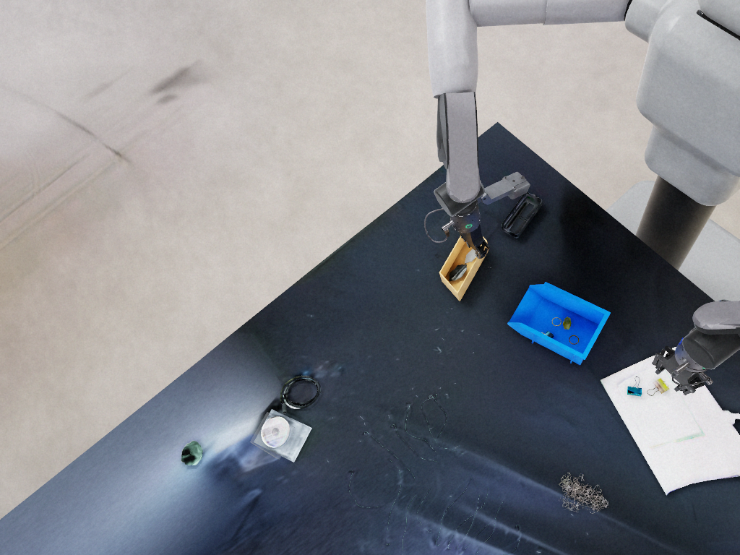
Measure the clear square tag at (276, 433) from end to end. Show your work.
Actual span ~ 11.0 cm
Opposite edges: (259, 425), (302, 447)
Apparent span = sqrt((302 - 259)**2 + (447 - 425)**2) = 48 px
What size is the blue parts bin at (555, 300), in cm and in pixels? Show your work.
Actual span ~ 18.1 cm
Opposite edges: (521, 301), (595, 340)
Apparent span = sqrt((595 - 521)**2 + (340 - 301)**2) = 84 px
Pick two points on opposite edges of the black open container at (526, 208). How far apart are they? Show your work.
Actual span ~ 11.6 cm
Opposite edges: (508, 233), (536, 195)
Apparent span = sqrt((536 - 508)**2 + (233 - 195)**2) = 47 px
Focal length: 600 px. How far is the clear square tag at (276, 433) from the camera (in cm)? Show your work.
Distance = focal length * actual span / apparent span = 600 * 11.0 / 48 = 137.5 cm
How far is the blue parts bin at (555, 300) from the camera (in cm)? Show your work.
Distance = focal length * actual span / apparent span = 600 * 18.1 / 84 = 129.3 cm
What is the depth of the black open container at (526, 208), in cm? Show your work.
Distance = focal length * actual span / apparent span = 600 * 11.6 / 47 = 148.1 cm
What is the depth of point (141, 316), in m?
2.43
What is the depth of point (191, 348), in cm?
232.2
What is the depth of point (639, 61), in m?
2.34
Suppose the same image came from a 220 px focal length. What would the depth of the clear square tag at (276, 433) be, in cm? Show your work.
Distance = focal length * actual span / apparent span = 220 * 11.0 / 48 = 50.4 cm
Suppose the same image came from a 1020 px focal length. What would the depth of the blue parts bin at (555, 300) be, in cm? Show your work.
Distance = focal length * actual span / apparent span = 1020 * 18.1 / 84 = 219.8 cm
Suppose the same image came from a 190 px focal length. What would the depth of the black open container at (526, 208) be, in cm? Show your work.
Distance = focal length * actual span / apparent span = 190 * 11.6 / 47 = 46.9 cm
